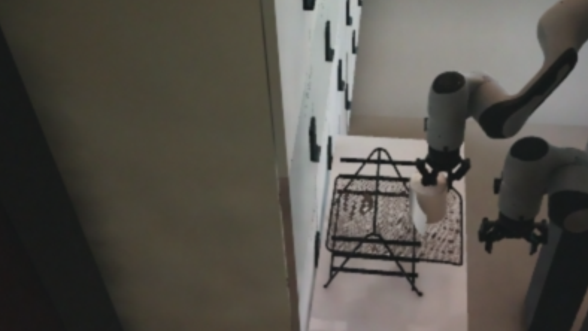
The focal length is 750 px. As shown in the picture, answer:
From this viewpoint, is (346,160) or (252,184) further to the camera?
(346,160)

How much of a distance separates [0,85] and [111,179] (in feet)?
1.05

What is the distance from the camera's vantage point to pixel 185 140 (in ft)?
4.53

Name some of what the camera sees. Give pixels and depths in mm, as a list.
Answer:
- locker door (308, 152): 1749 mm
- file tray rack (339, 254): 1911 mm
- toilet paper roll (436, 200): 1870 mm

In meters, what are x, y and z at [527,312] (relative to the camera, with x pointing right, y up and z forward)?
(0.854, -0.538, 2.769)

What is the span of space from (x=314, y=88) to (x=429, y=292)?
2.081ft

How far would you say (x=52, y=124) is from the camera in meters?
1.39

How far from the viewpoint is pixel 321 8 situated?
1.88 metres

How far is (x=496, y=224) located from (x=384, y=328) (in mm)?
444

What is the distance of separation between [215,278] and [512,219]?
2.169 feet

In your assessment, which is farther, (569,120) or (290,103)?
(569,120)

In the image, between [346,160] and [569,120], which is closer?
[346,160]

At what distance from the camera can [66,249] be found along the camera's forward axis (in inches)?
60.67

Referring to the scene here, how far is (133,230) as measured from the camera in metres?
1.60

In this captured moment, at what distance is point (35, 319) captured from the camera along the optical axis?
142.5 centimetres

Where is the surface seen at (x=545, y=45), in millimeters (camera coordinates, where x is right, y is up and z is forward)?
(552, 264, 1663)

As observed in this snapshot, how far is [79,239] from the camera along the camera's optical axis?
5.274ft

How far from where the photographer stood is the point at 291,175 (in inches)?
57.56
